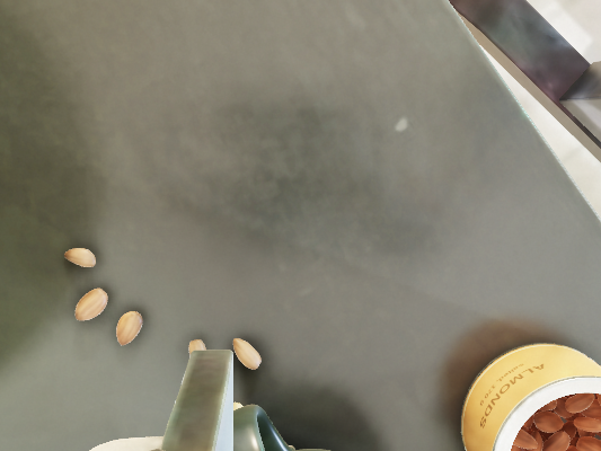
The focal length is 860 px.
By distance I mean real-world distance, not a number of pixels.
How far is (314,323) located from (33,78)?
0.601 feet

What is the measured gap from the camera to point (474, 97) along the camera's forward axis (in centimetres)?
43.0

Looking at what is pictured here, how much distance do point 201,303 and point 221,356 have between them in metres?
0.292

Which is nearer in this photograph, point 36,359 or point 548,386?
point 548,386

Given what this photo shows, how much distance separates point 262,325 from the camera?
0.440 metres

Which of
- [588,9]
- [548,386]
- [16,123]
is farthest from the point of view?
[588,9]

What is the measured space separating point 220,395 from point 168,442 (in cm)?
1.5

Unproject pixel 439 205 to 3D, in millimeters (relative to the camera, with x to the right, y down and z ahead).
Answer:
(70, -10, 436)

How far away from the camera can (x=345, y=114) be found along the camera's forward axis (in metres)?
0.428

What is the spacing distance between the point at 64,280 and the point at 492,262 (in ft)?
0.708

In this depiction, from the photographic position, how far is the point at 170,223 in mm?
432

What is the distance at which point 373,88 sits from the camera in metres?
0.427

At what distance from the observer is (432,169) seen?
1.423ft

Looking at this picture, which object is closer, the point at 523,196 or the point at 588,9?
the point at 523,196

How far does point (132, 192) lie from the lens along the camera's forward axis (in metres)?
0.429

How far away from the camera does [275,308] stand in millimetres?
439

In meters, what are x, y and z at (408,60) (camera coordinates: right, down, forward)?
(0.054, -0.082, 0.427)
